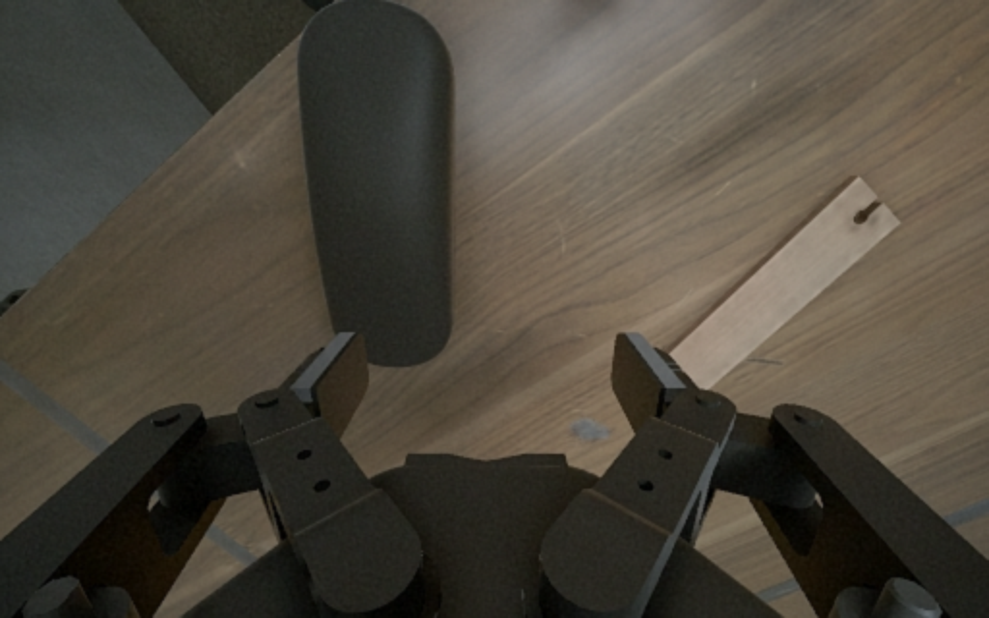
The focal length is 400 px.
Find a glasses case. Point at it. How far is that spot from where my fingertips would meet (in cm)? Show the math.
Where the fingertips would meet: pixel (489, 350), depth ~ 14.2 cm
Glasses case: pixel (362, 122), depth ~ 15.4 cm
Ahead = object depth - fingertip depth = 15.4 - 14.2 = 1.2 cm
Right of the fingertips ~ -5.0 cm
Down from the fingertips ~ -8.7 cm
Total distance = sqrt(ahead**2 + right**2 + down**2) = sqrt(1.2**2 + (-5.0)**2 + (-8.7)**2) = 10.1 cm
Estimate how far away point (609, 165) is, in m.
0.197
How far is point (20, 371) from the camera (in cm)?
24.3
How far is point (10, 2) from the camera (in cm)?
65.3
